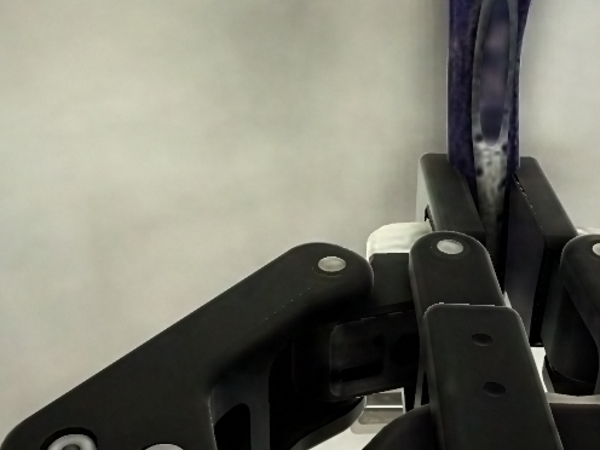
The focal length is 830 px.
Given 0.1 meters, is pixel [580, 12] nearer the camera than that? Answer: no
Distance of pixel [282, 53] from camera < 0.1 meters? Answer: no
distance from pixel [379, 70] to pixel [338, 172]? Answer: Around 0.025 meters, point to point.
